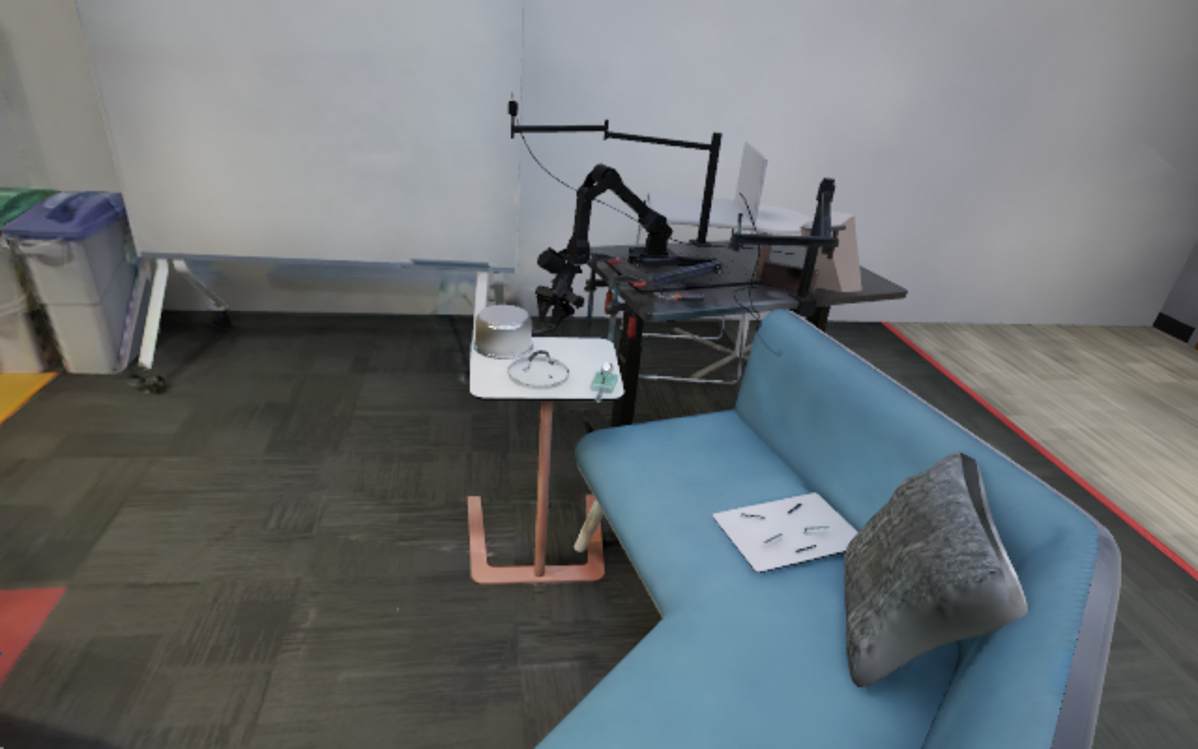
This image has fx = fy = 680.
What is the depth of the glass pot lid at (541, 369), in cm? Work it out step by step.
Actual span ≈ 16.3 cm
Edges: (507, 369), (568, 369)
Span in pixels = 568 - 507 = 61 px
Distance from the camera = focal length × actual span / span in pixels = 680 × 16.3 / 61 = 181.7 cm
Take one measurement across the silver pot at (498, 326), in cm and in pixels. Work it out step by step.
Actual span ≈ 16.3 cm
Edges: (514, 305), (514, 359)
Span in pixels = 359 - 305 = 54 px
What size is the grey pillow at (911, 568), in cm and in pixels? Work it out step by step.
Actual span ≈ 32.8 cm
Edges: (844, 597), (997, 532)
Span in pixels = √((997 - 844)² + (597 - 532)²) = 166 px
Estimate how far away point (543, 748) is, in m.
1.11
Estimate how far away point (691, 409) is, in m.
2.96
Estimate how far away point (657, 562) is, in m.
1.51
